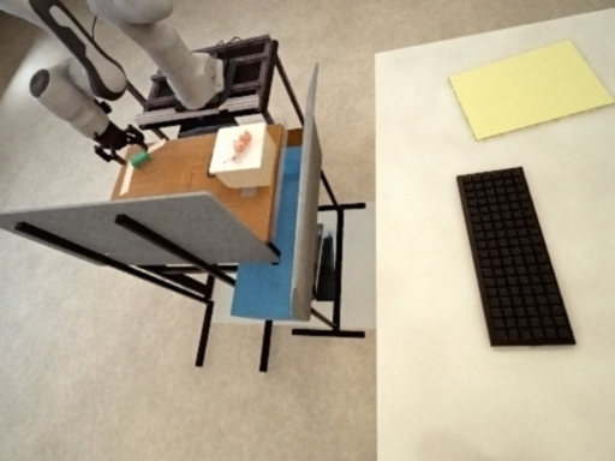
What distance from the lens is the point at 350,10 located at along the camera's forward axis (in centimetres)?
221.0

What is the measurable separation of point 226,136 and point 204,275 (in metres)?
0.938

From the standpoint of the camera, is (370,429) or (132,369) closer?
(370,429)

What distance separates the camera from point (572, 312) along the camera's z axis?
23.67 inches

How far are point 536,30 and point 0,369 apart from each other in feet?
8.946

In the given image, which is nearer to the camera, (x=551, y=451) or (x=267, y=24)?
(x=551, y=451)

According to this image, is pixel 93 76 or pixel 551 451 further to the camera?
pixel 93 76

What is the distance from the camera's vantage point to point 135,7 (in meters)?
0.847

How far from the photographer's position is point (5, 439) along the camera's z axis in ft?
5.396

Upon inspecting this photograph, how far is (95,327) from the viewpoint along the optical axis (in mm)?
1764

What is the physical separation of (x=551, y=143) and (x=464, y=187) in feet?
0.696

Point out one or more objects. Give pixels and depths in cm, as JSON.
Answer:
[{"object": "pink bunny toy", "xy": [243, 141], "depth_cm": 88.9}, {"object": "computer keyboard", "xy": [503, 215], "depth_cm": 68.3}]

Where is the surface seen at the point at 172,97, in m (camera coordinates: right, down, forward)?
(-0.498, -0.489, 1.258)

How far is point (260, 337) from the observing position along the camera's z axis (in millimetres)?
1493

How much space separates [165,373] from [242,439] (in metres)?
0.473

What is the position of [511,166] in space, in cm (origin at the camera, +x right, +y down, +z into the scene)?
(44.2, -13.9, 74.0)

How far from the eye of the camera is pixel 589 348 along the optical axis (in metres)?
0.574

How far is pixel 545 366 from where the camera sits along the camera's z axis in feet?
1.905
